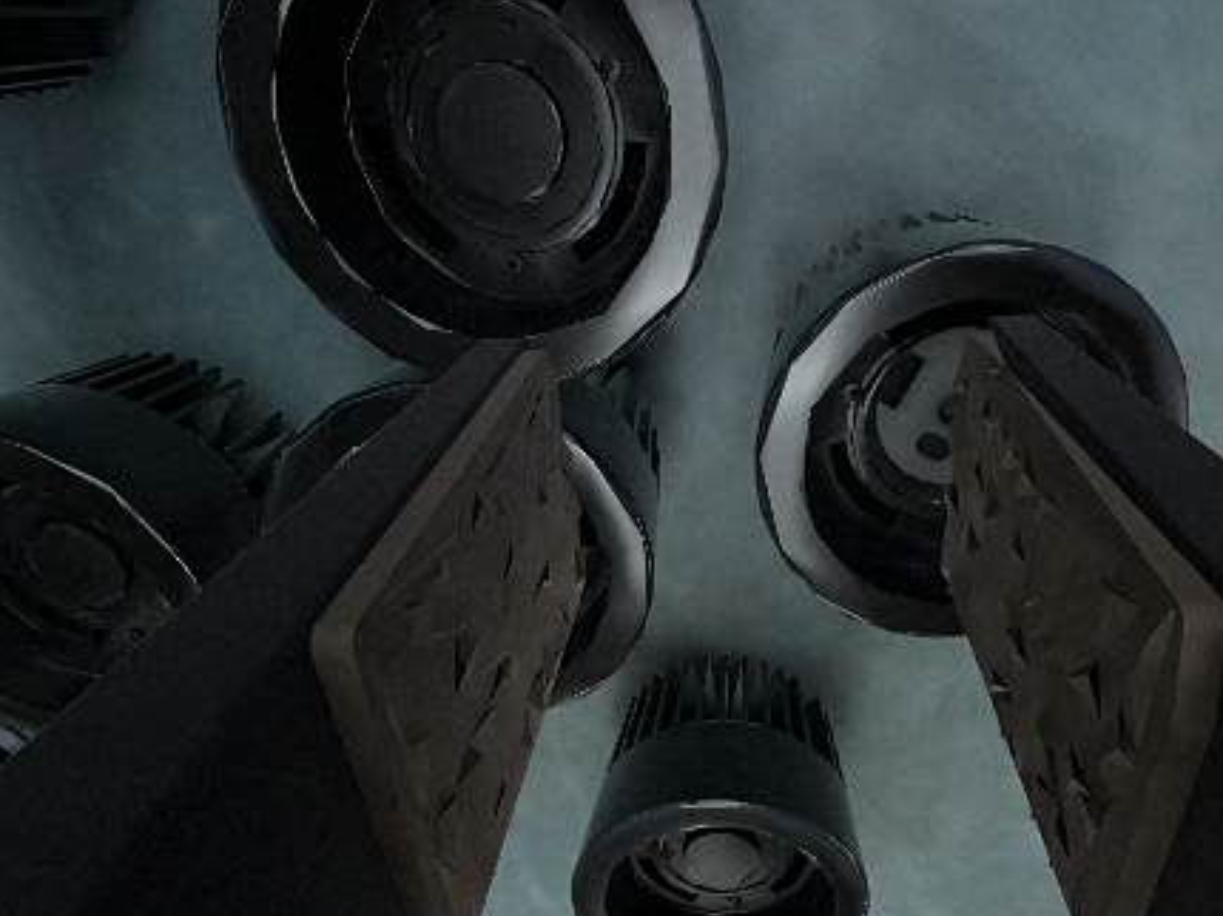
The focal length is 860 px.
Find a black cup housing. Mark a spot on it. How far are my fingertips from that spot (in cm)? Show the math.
Where the fingertips would meet: pixel (758, 465), depth: about 8.2 cm
Black cup housing: pixel (689, 877), depth: about 19.1 cm
Ahead = object depth - fingertip depth = 19.1 - 8.2 = 10.9 cm
Right of the fingertips: about -1.1 cm
Down from the fingertips: about 7.6 cm
Straight-line distance = sqrt(ahead^2 + right^2 + down^2) = sqrt(10.9^2 + (-1.1)^2 + 7.6^2) = 13.3 cm
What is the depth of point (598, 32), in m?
0.109
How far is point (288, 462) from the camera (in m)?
0.125
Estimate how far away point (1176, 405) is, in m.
0.117
